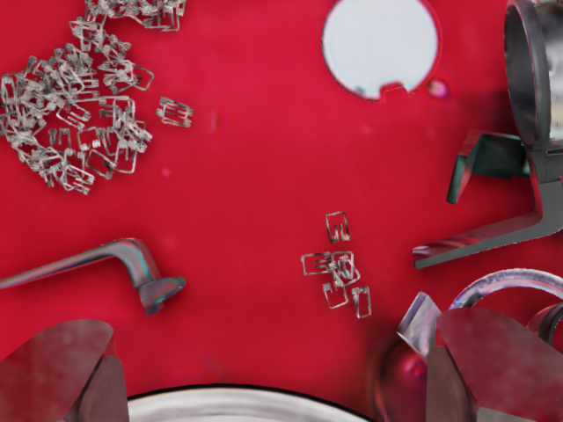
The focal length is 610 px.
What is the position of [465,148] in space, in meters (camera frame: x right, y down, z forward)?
(0.074, -0.025, 0.248)

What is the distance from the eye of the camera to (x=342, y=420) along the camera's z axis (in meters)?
0.244

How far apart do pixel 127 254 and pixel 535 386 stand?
7.91 inches

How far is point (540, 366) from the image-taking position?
13.6cm

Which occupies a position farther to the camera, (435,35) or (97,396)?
(435,35)

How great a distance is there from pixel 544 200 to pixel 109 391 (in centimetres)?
20.3

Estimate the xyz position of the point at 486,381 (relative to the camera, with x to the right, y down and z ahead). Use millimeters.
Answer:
(44, 36, 131)

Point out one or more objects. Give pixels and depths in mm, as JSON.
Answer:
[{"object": "spring", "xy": [329, 257], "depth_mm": 300}, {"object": "tangled springs", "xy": [108, 78], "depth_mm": 299}, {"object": "round flat disc", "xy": [366, 47], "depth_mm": 307}]

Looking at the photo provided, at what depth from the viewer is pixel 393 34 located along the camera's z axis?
30.7 cm

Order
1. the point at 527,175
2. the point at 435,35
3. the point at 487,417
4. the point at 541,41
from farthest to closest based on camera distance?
the point at 435,35
the point at 527,175
the point at 541,41
the point at 487,417

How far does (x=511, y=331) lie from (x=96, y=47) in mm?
236

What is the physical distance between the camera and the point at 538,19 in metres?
0.235

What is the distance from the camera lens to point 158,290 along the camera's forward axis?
28.7 centimetres

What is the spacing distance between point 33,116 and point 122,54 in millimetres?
54

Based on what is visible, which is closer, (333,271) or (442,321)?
(442,321)

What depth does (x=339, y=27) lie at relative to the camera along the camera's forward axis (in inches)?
12.06

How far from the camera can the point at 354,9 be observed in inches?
12.06

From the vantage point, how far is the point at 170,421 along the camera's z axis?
0.820ft
